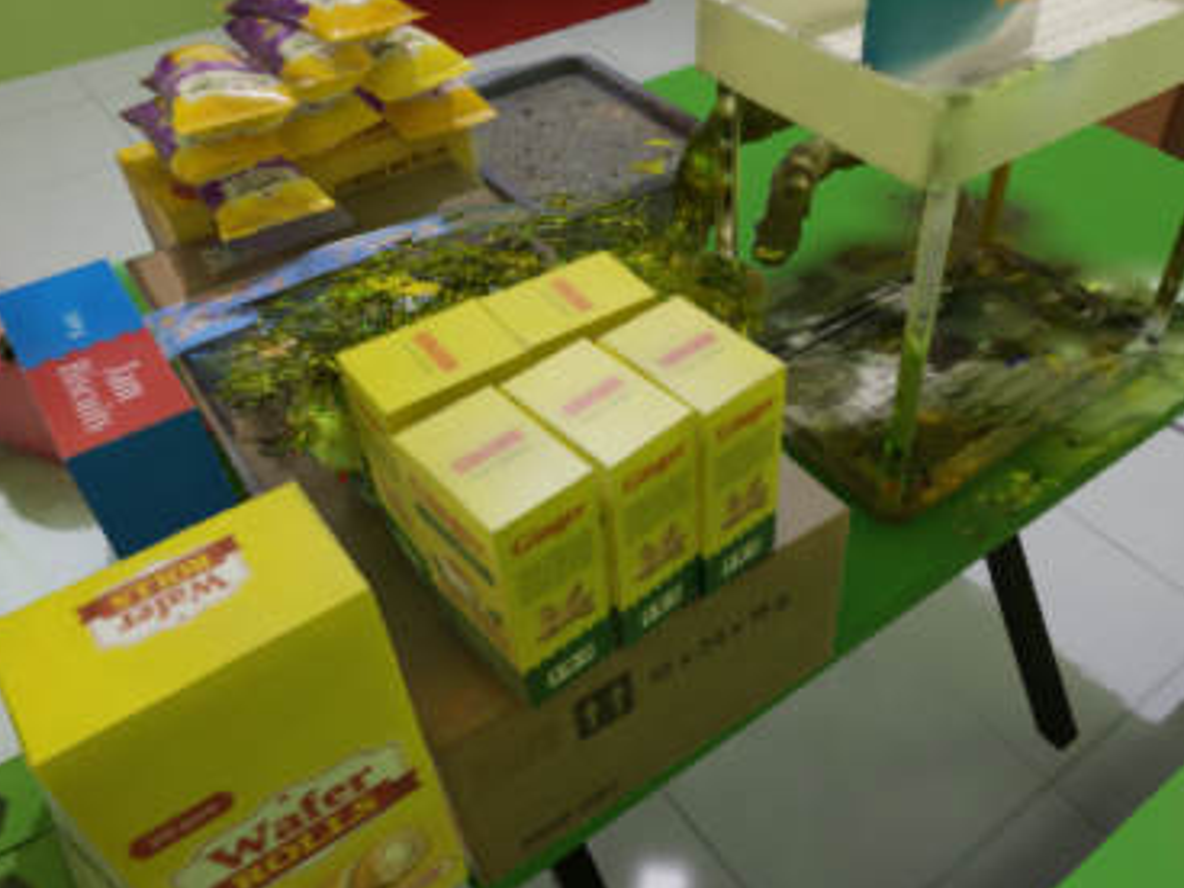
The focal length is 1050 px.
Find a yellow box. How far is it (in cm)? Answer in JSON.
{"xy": [529, 609], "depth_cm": 40.2}
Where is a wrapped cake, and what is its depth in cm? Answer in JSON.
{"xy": [333, 78], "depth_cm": 66.0}
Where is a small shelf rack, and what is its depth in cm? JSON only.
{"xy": [777, 33], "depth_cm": 55.3}
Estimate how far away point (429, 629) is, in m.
0.472
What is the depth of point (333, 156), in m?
0.731
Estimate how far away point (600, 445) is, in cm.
39.4
